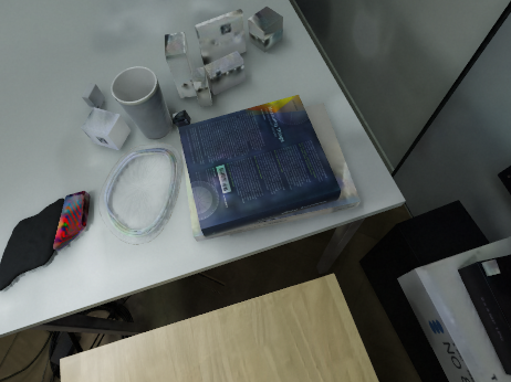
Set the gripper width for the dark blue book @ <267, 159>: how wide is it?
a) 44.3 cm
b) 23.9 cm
b
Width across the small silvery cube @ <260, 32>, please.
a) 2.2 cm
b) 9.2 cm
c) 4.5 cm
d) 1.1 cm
b
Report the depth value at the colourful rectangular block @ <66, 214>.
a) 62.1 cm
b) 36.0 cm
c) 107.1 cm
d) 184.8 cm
a
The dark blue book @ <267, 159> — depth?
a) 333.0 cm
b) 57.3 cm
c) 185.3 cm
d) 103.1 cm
b
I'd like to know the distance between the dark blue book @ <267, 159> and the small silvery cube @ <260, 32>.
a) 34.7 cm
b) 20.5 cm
a
